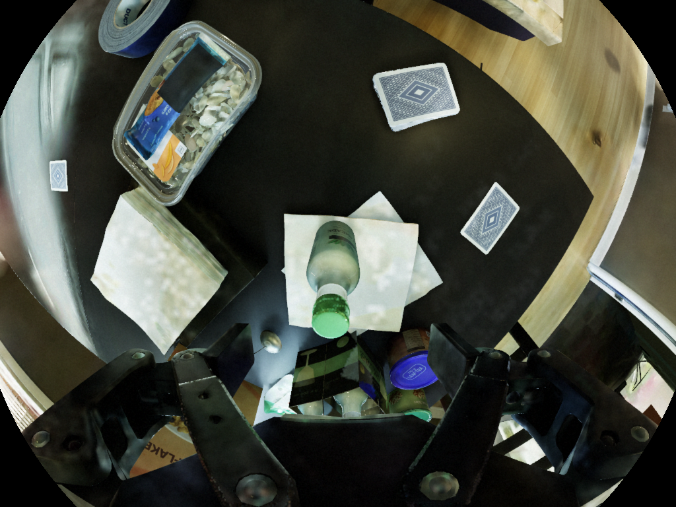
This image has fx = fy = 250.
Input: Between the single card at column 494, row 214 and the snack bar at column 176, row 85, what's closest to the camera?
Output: the snack bar
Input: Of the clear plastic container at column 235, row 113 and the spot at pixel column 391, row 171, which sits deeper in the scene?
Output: the spot at pixel column 391, row 171
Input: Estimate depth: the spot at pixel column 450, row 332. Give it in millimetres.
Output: 97 mm
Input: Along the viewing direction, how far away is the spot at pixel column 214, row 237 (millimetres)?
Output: 278 mm
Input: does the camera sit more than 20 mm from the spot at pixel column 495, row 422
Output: yes
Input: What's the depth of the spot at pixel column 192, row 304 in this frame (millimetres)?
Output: 259 mm
